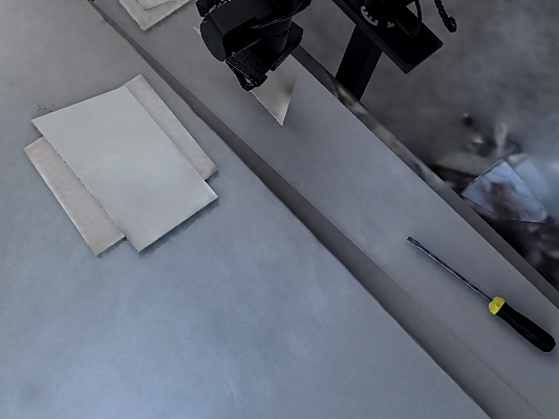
[request] Give me the range from the camera to the light square scrap seen at (81,211). Reply in plain English.
[reply] Somewhere near 4.4 feet.
[request] How far back from the lens is the offcut seen at (143,199)? Reply in plain English.
[reply] Roughly 4.5 feet.
[request] Could you estimate how much farther the bluish-grey plastic bag seen at (497,196) is from the camera than pixel (198,142)? Reply in plain English.
[reply] Around 3.4 feet deeper.
[request] How far off is pixel (74,256) from whoever took this picture? Reply in plain English.
[reply] It's 4.3 feet away.
[request] From the light square scrap seen at (81,211), how far is the bluish-grey plastic bag seen at (497,196)? Reply in plain English.
[reply] That's roughly 4.5 feet.
